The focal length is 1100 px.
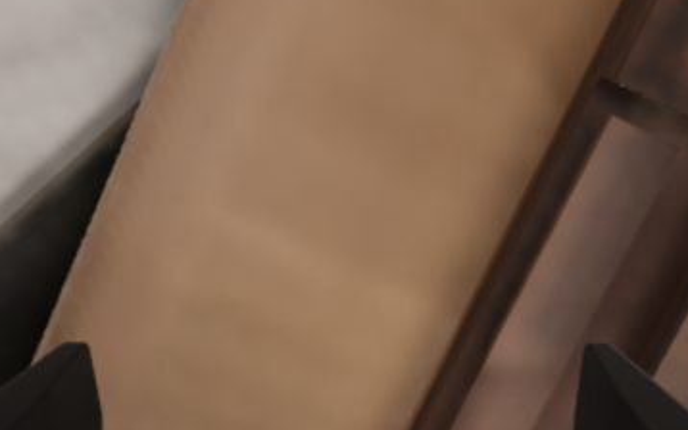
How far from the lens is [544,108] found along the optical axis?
248mm

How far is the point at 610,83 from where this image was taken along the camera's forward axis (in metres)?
0.231

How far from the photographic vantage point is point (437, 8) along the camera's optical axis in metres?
0.243

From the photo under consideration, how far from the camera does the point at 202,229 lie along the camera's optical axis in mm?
253

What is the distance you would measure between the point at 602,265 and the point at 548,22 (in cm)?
5.5

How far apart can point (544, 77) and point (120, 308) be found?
111 millimetres

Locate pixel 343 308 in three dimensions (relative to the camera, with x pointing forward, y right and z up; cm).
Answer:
(25.7, 0.0, -2.2)

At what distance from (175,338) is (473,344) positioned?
0.070 metres

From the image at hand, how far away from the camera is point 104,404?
0.262m

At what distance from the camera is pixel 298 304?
25.7 centimetres

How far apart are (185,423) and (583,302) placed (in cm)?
9.8

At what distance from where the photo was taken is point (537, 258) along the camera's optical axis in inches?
9.25

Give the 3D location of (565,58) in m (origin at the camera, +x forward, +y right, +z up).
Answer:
(0.245, 0.049, 0.035)

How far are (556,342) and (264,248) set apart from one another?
0.069 m

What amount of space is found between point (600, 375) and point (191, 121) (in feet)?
0.486

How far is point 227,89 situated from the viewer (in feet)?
0.809

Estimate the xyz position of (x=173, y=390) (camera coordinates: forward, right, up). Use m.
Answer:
(0.261, -0.040, -0.042)

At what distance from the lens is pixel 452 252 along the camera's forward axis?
0.254m
